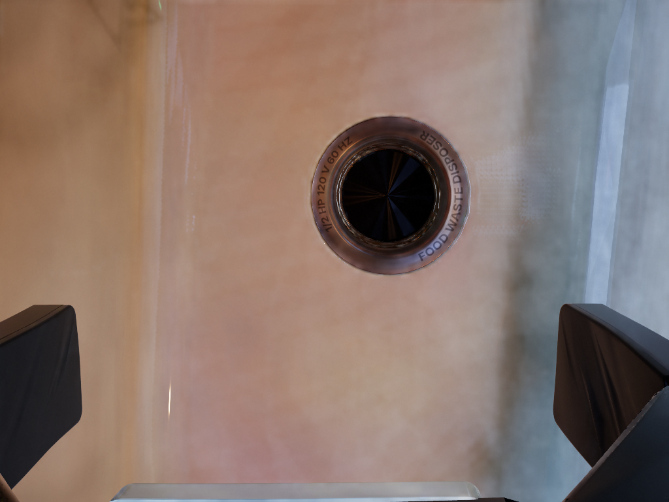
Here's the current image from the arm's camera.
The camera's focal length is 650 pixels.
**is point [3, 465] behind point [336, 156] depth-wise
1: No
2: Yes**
1

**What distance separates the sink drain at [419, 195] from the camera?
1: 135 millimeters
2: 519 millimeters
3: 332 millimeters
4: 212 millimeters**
2

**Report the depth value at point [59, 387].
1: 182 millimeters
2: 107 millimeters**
2

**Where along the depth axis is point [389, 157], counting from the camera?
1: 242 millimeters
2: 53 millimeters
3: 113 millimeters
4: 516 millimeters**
4

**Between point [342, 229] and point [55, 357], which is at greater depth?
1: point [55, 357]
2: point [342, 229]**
2

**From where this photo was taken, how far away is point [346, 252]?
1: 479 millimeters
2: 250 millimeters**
1

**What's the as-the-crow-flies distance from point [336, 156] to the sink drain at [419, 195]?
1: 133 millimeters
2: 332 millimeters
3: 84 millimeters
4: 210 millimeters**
3

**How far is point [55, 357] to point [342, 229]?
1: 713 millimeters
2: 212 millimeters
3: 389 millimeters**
3

